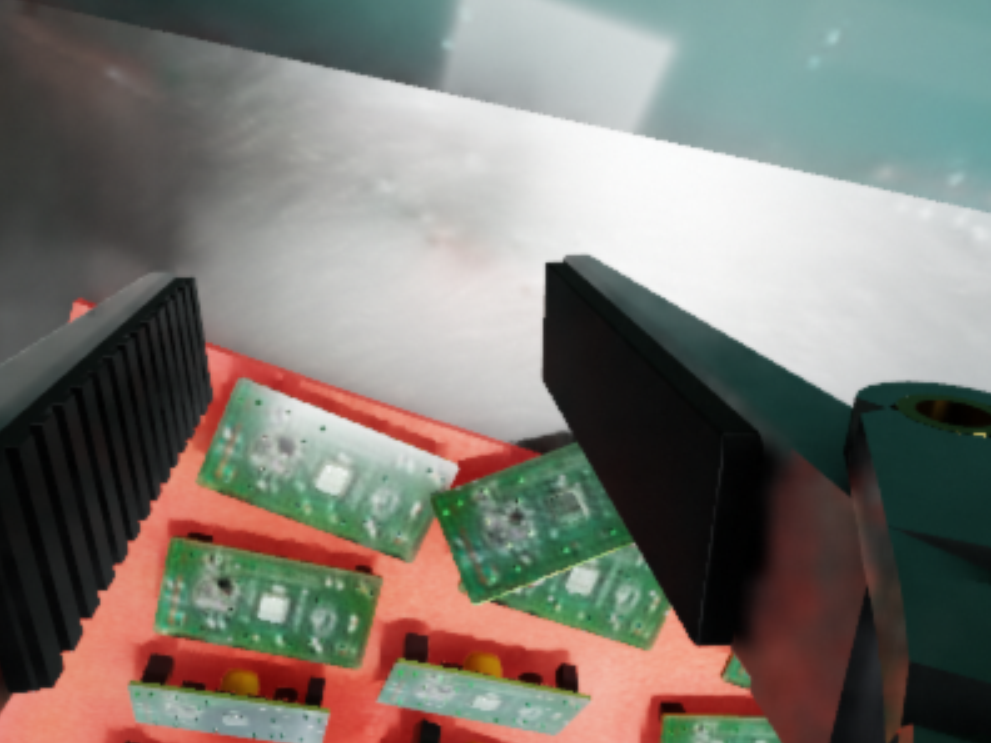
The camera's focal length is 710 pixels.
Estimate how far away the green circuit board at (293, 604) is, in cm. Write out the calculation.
True size ≈ 5.6 cm
Edge pixels: (163, 580), (372, 620)
Apparent size = √((372 − 163)² + (620 − 580)²) = 213 px
Distance from the camera = focal length × true size / apparent size = 710 × 5.6 / 213 = 18.7 cm
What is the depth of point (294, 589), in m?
0.190
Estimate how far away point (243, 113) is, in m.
0.151
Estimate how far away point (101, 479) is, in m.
0.071
